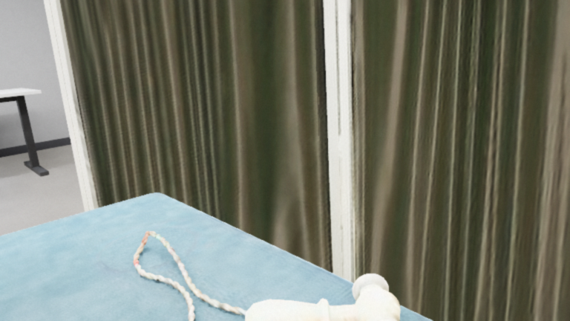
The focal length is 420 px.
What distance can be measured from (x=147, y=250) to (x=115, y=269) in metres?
0.05

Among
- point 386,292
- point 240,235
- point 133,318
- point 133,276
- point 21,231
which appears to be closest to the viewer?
point 386,292

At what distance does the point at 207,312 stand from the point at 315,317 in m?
0.11

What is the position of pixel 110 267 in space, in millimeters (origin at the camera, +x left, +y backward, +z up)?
(202, -492, -125)

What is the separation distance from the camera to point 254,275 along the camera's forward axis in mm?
454

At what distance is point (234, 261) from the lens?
1.600ft

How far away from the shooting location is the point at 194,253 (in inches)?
20.25

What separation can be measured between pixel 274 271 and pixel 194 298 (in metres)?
0.09

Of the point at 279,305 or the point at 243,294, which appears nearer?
the point at 279,305

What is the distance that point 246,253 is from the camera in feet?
1.66

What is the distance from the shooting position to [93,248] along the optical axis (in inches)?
21.46

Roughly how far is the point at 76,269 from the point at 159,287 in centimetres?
12.3

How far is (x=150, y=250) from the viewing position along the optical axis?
0.53 meters

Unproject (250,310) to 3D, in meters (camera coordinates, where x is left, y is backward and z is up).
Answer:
(0.028, -0.348, -0.124)

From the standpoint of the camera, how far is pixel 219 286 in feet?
1.44

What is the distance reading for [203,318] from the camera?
387 millimetres
